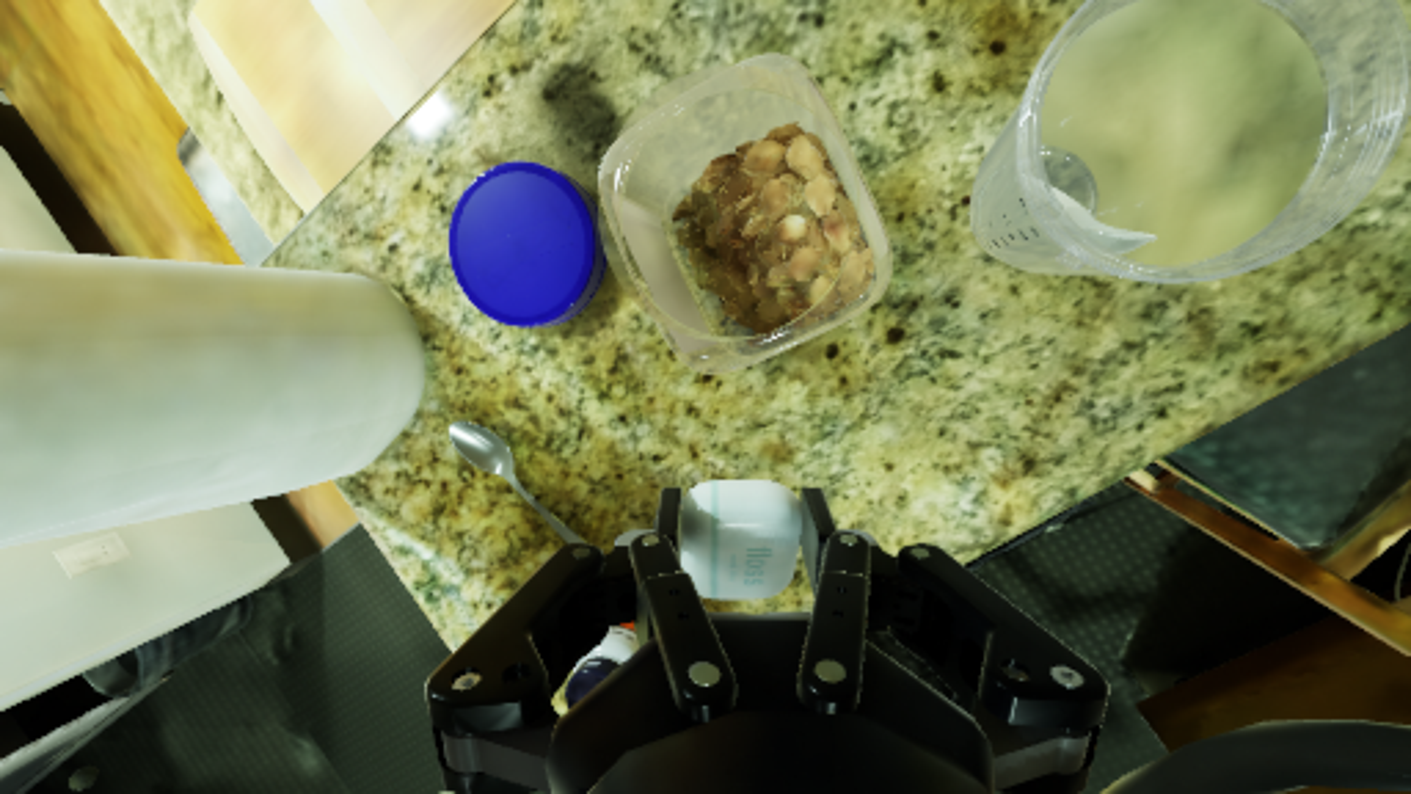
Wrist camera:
The metal spoon at column 467, row 439 and the white paper towel roll differ in depth, and the closer of them is the white paper towel roll.
The clear plastic container at column 679, row 194 has a width of 4 inches.
The distance between the camera and the clear plastic container at column 679, row 194 comes out to 16 inches.
The vector from the white paper towel roll at column 89, row 373 to the clear plastic container at column 679, row 194 has a length of 12 inches.
